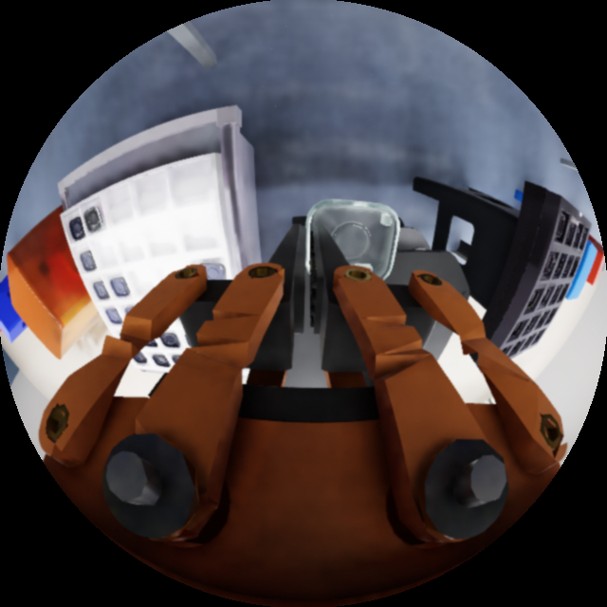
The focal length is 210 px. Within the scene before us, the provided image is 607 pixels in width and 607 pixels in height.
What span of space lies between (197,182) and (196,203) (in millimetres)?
33

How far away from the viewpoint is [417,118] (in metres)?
0.440

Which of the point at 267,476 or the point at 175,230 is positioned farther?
the point at 175,230

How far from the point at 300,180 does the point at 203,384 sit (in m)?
0.690

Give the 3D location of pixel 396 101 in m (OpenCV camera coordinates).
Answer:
(0.306, -0.664, 0.409)

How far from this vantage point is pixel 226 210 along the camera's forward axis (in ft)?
0.955

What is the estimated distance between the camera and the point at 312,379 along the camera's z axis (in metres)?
0.511

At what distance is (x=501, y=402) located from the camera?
1.8cm

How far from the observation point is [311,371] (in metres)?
0.487

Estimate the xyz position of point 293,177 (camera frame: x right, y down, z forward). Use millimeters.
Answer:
(-31, -394, 578)

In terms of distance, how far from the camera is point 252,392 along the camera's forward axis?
0.083ft

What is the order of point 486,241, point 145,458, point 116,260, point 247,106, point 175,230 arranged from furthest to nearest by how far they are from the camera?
point 247,106 → point 486,241 → point 116,260 → point 175,230 → point 145,458

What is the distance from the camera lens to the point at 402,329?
0.095 feet

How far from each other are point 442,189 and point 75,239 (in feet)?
3.078

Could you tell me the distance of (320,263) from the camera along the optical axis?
63 millimetres

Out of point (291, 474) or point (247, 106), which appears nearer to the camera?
point (291, 474)

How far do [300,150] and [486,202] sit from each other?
1.777 ft
